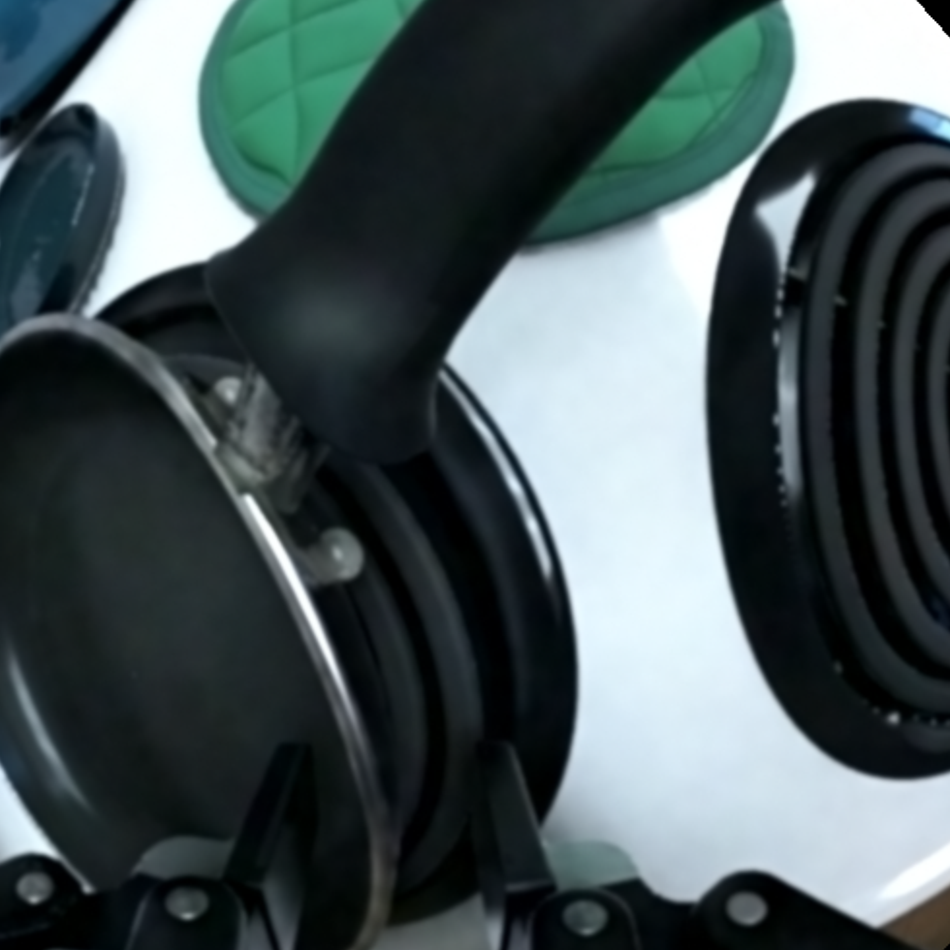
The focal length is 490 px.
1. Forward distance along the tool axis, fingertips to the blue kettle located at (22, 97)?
roughly 9 cm
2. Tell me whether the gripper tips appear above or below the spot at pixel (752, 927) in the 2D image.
above
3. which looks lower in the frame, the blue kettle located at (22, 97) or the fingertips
the fingertips
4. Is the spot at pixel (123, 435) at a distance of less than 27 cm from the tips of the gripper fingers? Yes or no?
yes
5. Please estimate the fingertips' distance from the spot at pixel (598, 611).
roughly 6 cm
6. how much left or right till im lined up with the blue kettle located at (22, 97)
left 23 cm
